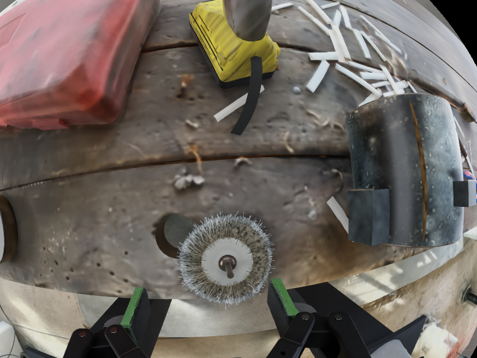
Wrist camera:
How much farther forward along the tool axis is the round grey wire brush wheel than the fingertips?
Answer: The remaining forward travel before the fingers are even with the round grey wire brush wheel is 54 mm.
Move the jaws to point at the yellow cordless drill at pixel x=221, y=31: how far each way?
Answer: Aiming the tool tip at the yellow cordless drill without moving forward requires 15 mm right and 218 mm up.
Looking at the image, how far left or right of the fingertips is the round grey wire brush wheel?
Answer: The left/right displacement of the round grey wire brush wheel relative to the tool tip is 16 mm right.
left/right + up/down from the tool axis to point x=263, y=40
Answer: To center point x=263, y=40 on the tool axis, the gripper moves 51 mm right and 204 mm up.
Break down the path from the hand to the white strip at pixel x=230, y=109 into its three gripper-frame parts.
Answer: Along the gripper's own axes, the white strip at pixel x=230, y=109 is offset from the fingertips by 27 mm right, 144 mm up and 97 mm forward.
